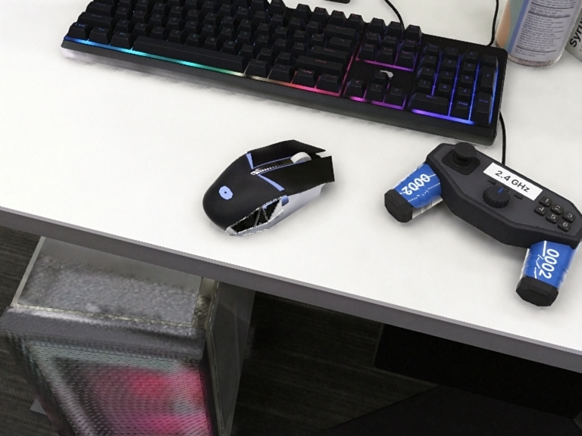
> Work out which of the black keyboard at column 271, row 44 and the point at column 260, row 269 is closer to the camera.
The point at column 260, row 269
> How far is the point at column 526, row 371 from me, looking through this camera? In cm, please.
About 113.3 centimetres
> How far apart, point to point, are the black keyboard at column 271, row 44 and the point at column 526, row 371? In cm, please.
About 75.8 centimetres
